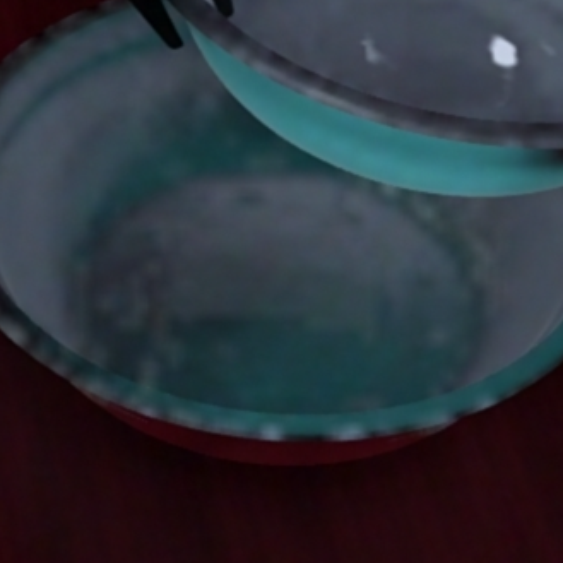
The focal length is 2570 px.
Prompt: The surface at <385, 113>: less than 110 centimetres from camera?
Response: yes

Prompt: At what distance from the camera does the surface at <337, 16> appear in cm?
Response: approx. 70.8 centimetres

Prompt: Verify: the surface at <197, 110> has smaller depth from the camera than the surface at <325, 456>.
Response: no

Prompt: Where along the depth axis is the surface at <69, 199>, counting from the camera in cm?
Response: approx. 74.3 centimetres

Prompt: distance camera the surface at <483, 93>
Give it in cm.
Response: approx. 69.2 centimetres

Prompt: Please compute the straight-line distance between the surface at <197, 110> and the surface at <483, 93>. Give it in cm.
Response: approx. 10.9 centimetres

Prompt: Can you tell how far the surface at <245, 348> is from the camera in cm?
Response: approx. 71.4 centimetres

